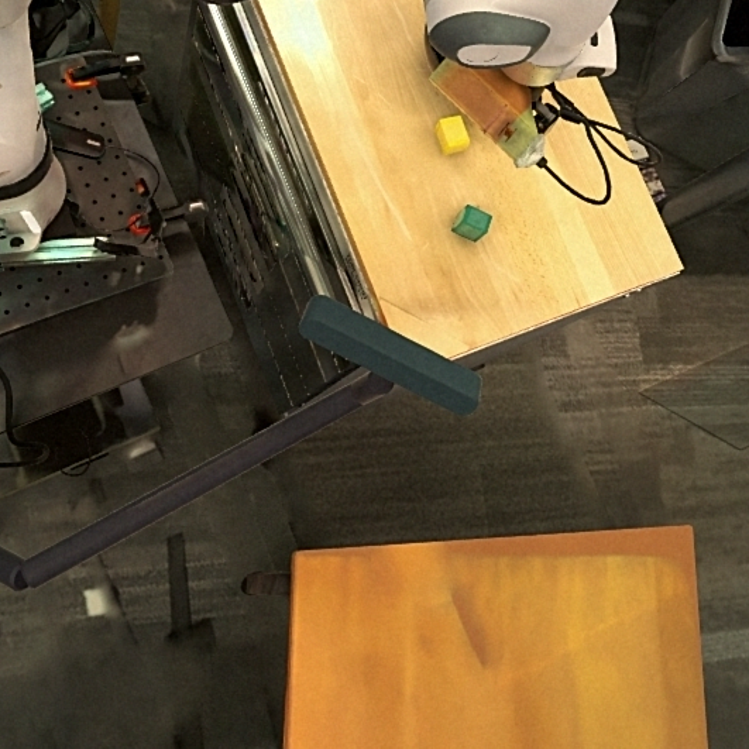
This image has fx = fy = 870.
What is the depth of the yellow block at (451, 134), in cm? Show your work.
Real size ≈ 4.9 cm
Edge pixels: (446, 118), (458, 152)
Apparent size = √((458 − 446)² + (152 − 118)²) = 36 px
Depth = focal length × real size / apparent size = 870 × 4.9 / 36 = 118.4 cm
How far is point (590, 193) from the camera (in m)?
1.227
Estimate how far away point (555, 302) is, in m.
1.166
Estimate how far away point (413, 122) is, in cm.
117.3
